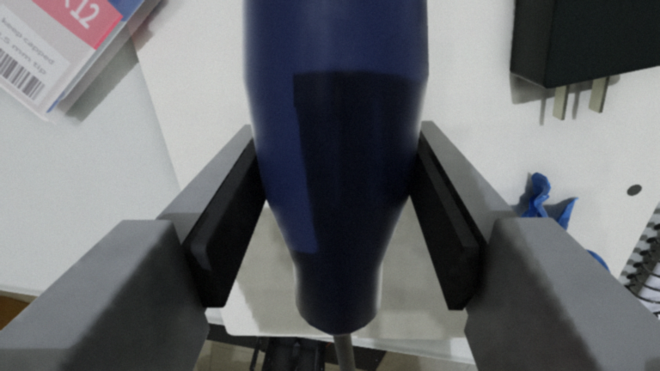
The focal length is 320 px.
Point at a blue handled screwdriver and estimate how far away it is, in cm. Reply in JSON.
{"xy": [327, 95], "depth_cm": 4.5}
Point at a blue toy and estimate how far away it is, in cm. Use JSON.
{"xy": [540, 189], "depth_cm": 14.3}
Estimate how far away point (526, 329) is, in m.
0.03
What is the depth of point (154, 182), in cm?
16.0
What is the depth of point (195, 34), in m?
0.12
